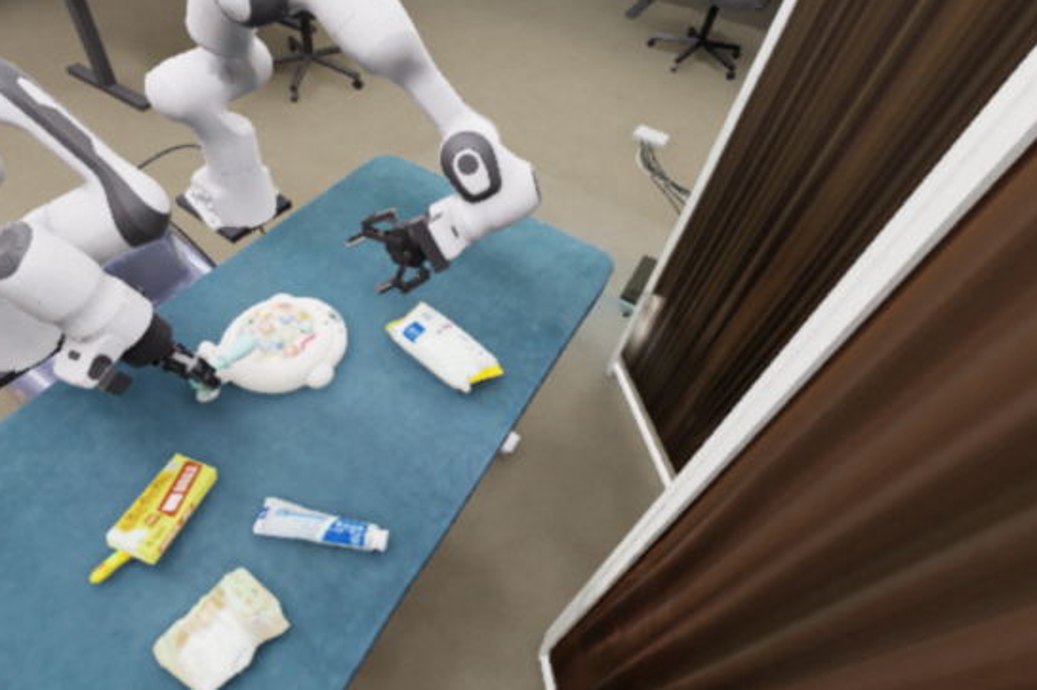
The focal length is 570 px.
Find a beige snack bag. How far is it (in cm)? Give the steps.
Position in the image: (206, 652)
Endpoints: (194, 606), (249, 665)
Span in the image = sqrt((249 - 194)^2 + (665 - 606)^2) = 81 px
Real span: about 10.4 cm
Depth = focal length * real span / span in the image = 570 * 10.4 / 81 = 73.2 cm
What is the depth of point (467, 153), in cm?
84.8
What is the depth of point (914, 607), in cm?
39.5
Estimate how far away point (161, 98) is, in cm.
99.8
